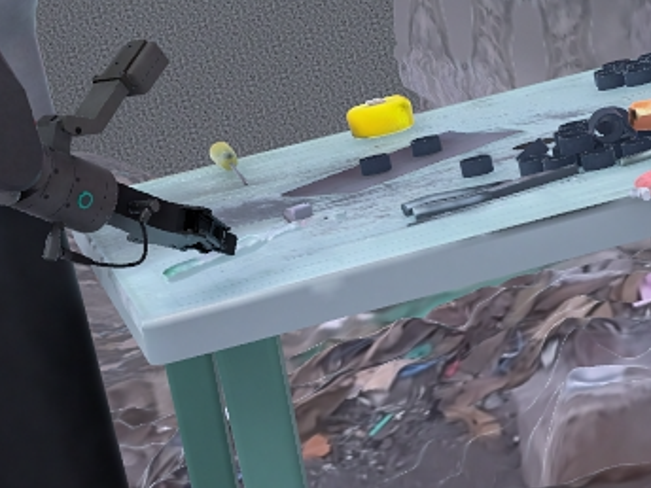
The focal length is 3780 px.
Camera-wise, the sandpaper sheet at pixel [352, 180] or the point at [140, 50], which is closer?
point at [140, 50]
Distance, the yellow tape measure at pixel [360, 122] to the sandpaper sheet at pixel [352, 180] in cm? Digits only.
28
Taking depth into account, what's the distance between the point at [93, 125] and the point at [27, 316] in cm? Digits only.
48
